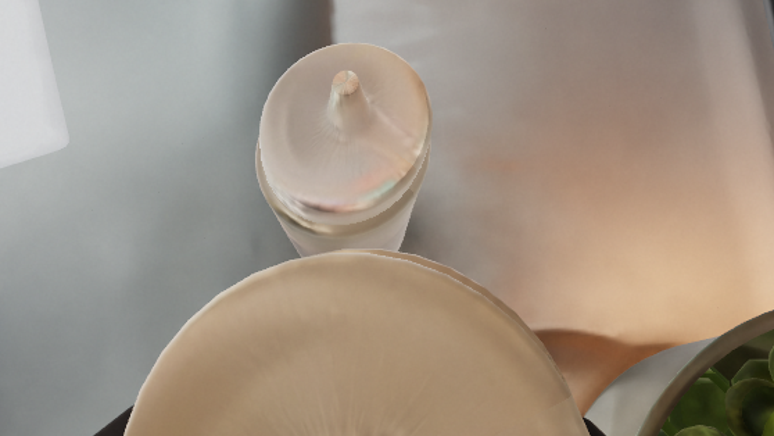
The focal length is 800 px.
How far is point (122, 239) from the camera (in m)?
0.357
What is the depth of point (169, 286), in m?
0.351
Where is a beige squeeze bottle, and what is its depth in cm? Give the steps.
Location: (343, 172)
Opposite edges: (256, 150), (431, 150)
Span in the image = 431 - 256 = 175 px
True span ≈ 4.5 cm
Distance = focal length * true span / span in the image = 800 * 4.5 / 175 = 20.6 cm
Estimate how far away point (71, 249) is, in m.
0.355
